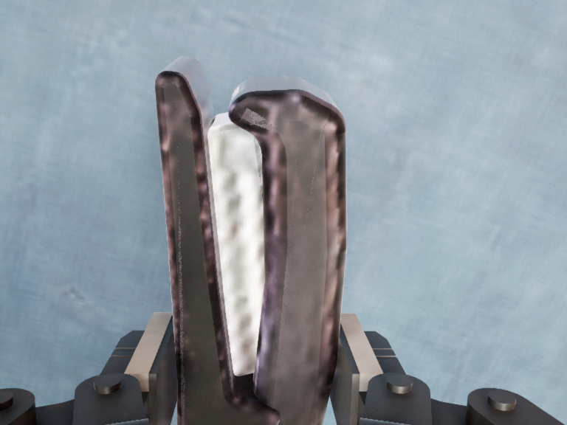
camera to point [524, 13] longer than camera to point [300, 128]?
Yes
Would point [522, 328] be farther from the viewpoint than the stapler at [231, 199]?
Yes
Guess how far point [88, 200] is from the lens.
The camera is 19.9 cm from point [88, 200].
What is the Euclidean distance between point [88, 200] and the stapler at [231, 199]?
Somewhere around 9.2 cm.
Estimate the distance between the camera and point [138, 367].
It's roughly 12.0 cm from the lens.
How far is it from point [7, 1] over to point [522, 328]?
That's roughly 21.9 cm.
